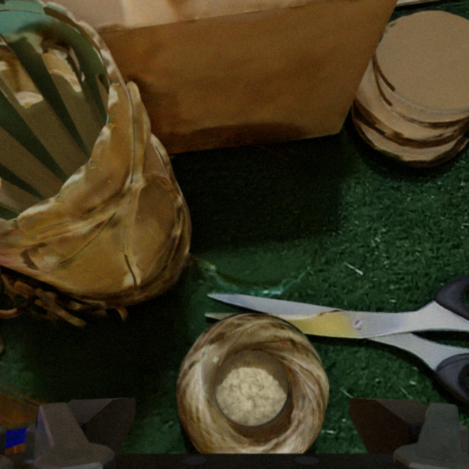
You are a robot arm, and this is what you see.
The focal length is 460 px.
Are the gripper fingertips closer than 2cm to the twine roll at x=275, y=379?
No.
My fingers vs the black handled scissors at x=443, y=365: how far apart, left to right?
Roughly 0.093m right.
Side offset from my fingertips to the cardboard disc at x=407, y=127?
Approximately 0.082m right.
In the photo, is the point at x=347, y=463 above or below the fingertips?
The point at x=347, y=463 appears below the fingertips in the photo.
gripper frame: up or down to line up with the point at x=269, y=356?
You'd move up.
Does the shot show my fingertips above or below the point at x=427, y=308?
The fingertips appear below the point at x=427, y=308 in the shot.
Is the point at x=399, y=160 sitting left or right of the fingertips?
Hmm, right.
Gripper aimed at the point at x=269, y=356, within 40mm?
Yes.
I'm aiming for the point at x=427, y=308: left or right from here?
Right, judging by the image.
